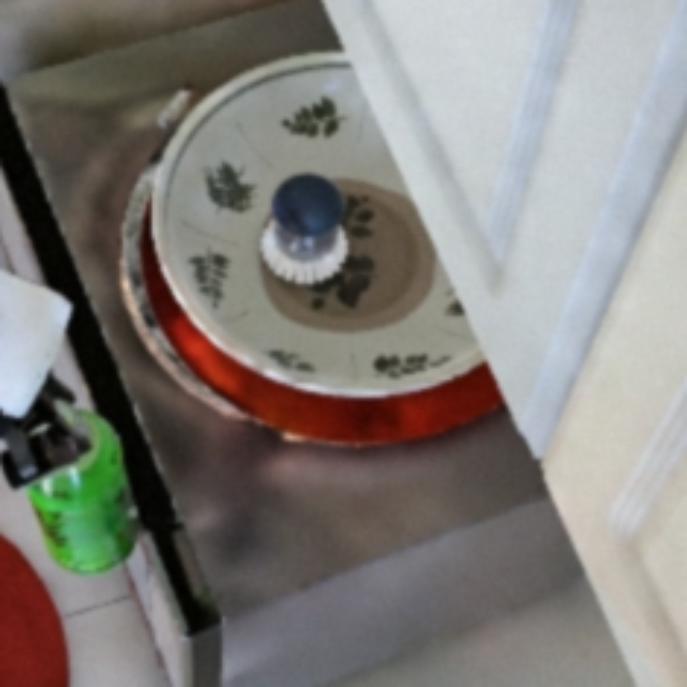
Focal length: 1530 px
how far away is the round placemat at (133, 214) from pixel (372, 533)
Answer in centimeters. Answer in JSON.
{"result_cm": 34.8}

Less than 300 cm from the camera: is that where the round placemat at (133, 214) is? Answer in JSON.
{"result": true}

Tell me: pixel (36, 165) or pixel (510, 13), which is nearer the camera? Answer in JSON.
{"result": "pixel (510, 13)"}

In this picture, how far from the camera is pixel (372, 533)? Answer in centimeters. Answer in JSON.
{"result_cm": 118.3}

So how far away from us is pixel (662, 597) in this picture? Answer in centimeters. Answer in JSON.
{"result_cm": 67.1}

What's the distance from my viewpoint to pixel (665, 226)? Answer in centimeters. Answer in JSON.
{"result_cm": 57.3}

